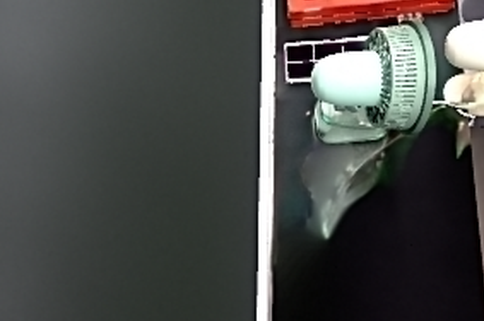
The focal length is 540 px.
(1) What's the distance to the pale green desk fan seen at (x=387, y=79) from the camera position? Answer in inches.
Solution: In this image, the depth of the pale green desk fan seen at (x=387, y=79) is roughly 34.9 inches.
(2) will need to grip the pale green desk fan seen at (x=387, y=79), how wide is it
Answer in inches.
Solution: From the image, the width of the pale green desk fan seen at (x=387, y=79) is estimated at 7.6 inches.
